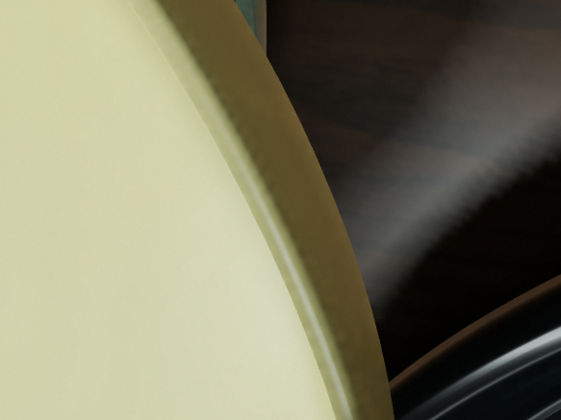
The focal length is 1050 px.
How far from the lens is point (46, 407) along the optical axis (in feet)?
0.393

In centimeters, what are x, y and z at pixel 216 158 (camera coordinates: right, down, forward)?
(-0.6, -0.5, 9.3)

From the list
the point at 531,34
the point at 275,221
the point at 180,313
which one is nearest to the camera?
the point at 275,221

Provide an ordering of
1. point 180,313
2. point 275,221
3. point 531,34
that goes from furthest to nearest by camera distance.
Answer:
point 531,34
point 180,313
point 275,221

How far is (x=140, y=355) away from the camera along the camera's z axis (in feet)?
0.358

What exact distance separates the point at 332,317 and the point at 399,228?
93 mm

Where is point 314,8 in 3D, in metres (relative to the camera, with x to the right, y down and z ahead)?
(0.005, -0.029, 0.151)

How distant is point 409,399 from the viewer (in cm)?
14.6

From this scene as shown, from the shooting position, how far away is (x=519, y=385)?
13.8cm

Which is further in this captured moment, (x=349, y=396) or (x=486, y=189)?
(x=486, y=189)

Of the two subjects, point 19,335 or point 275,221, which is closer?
point 275,221

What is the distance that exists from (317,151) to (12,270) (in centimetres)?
6.2

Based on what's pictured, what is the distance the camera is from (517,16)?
0.451 feet

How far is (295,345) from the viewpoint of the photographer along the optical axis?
3.89 inches

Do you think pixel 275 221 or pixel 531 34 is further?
pixel 531 34

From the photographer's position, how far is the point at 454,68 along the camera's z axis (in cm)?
14.5

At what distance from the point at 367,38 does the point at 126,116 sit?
62 millimetres

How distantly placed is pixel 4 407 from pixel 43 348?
13 mm

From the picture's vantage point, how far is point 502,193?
15.1 centimetres

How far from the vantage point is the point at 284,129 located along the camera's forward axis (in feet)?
0.245

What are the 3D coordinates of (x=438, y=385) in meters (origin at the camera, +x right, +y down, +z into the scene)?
(0.021, 0.024, 0.142)

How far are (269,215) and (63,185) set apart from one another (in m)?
0.041

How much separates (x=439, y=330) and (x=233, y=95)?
108 mm
